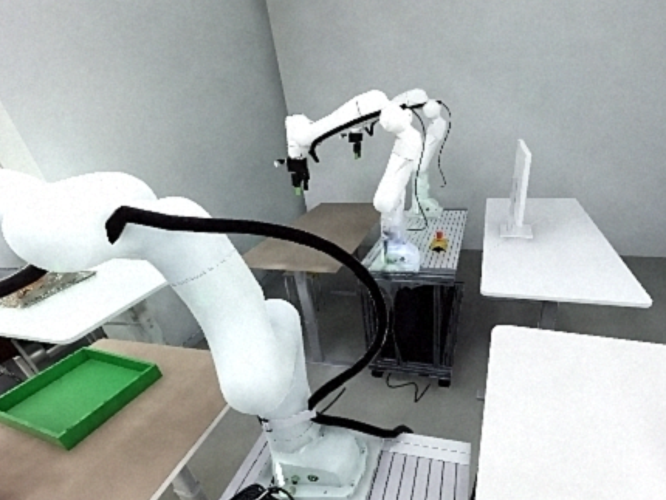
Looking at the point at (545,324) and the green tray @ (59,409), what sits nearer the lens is the green tray @ (59,409).
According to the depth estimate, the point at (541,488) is 493 mm from the camera.
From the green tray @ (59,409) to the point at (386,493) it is 818 mm.
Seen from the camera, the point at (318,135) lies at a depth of 1508 mm.
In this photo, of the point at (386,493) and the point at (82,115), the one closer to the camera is the point at (386,493).
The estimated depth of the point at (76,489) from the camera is 684 mm.
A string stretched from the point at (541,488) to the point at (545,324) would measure 1031 mm.
